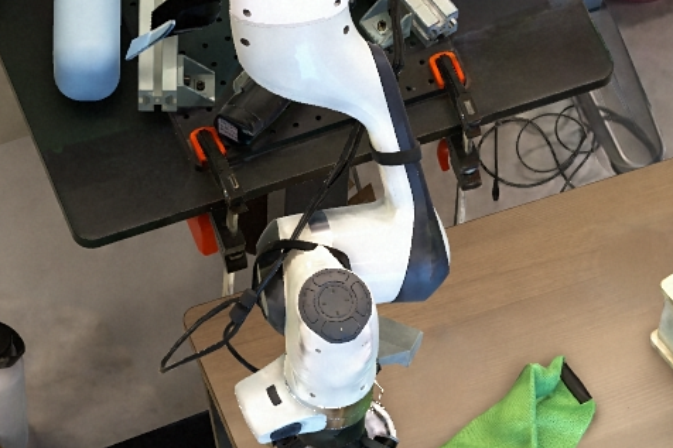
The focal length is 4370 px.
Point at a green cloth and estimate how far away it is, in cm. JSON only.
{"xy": [550, 409], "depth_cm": 446.7}
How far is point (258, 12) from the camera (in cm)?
400.7
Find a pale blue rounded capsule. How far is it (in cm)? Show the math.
Location: (85, 17)
Opposite edges: (54, 26), (119, 26)
Apparent size = 119 − 54 = 65 px
True size ≈ 6.7 cm
Distance = focal length × true size ÷ apparent size = 4370 × 6.7 ÷ 65 = 450.4 cm
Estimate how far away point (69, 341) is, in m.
5.258
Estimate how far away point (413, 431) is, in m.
4.445
